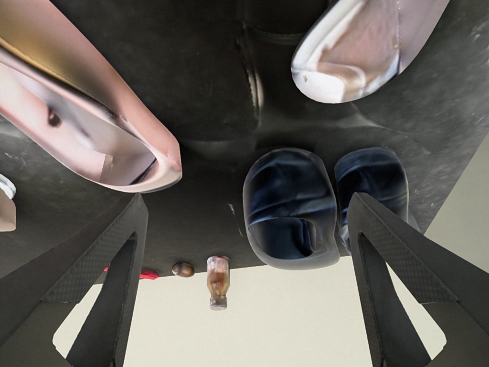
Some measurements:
Question: Compute the distance from the fingertips to the dark shoes at (x=303, y=231). (in centimetres) Number only.
Answer: 29.5

Question: What's the camera's distance to the small bottle at (x=222, y=285), in centimetres? Number only.
Answer: 50.3

Question: How far forward, along the gripper's axis, is the point at (x=403, y=193) from the tips of the jaws, in centimetres? Number only.
Answer: 12.9

Question: I need to center on the small bottle at (x=222, y=285). Shift left or right?
Answer: left

Question: Should the TCP slide left or right to align with the point at (x=373, y=32)?
Answer: right

Question: gap between jaw tips and the point at (x=345, y=164), in centimetres? Number only.
Answer: 20.7

Question: Please report the left/right offset of the point at (x=403, y=193) from the gripper. (in centimetres) Number only. Use signs: + is left.
Answer: -14.4

